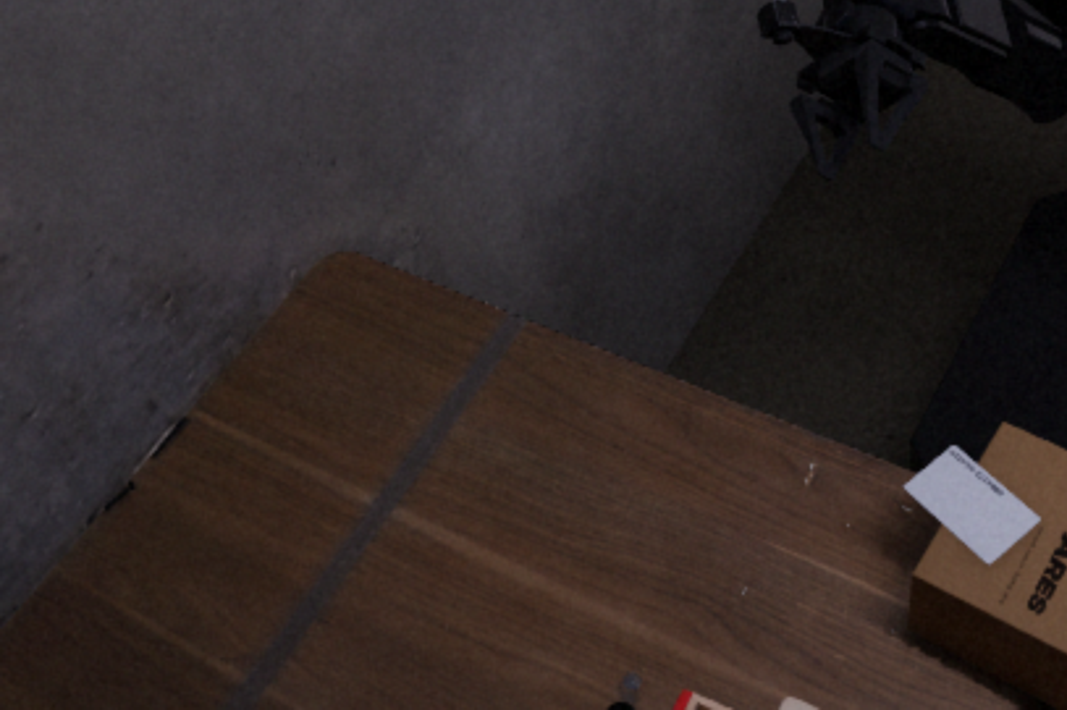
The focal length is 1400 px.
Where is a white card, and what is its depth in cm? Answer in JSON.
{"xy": [960, 485], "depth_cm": 104.0}
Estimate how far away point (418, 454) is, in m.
1.22
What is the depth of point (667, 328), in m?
2.26
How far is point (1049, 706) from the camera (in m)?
1.01
